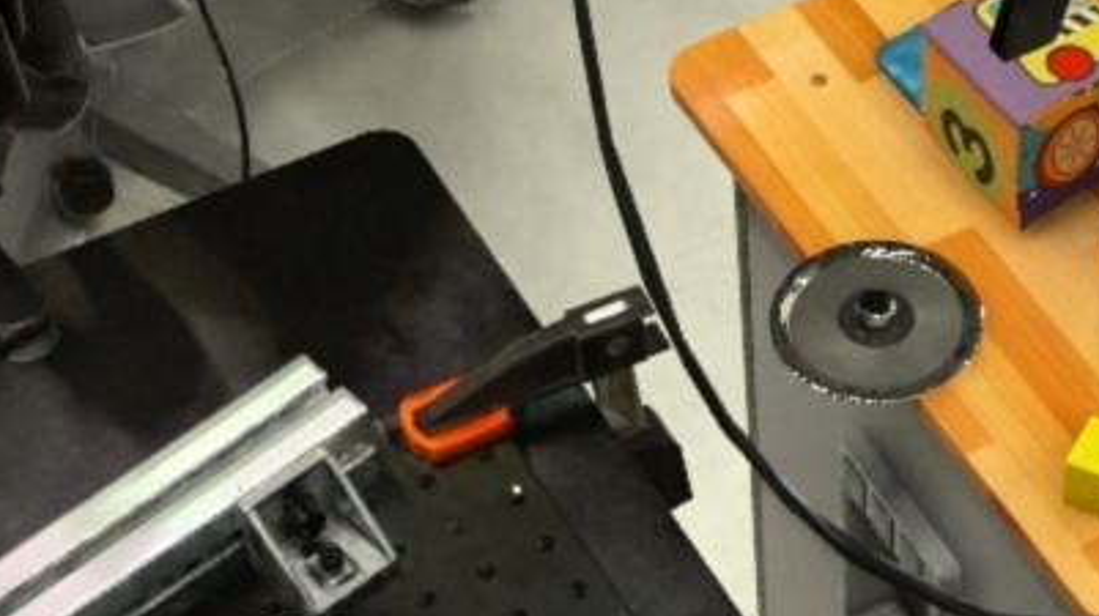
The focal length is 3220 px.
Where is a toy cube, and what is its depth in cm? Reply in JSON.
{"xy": [1037, 105], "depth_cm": 145.9}
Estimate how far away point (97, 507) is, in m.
1.176
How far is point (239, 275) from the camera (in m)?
1.315
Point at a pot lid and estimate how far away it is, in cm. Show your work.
Location: (850, 343)
Edge pixels: (770, 321), (983, 321)
Apparent size = 983 − 770 = 213 px
True size ≈ 9.8 cm
Distance from the camera = focal length × true size ÷ apparent size = 3220 × 9.8 ÷ 213 = 148.2 cm
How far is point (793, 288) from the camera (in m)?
1.496
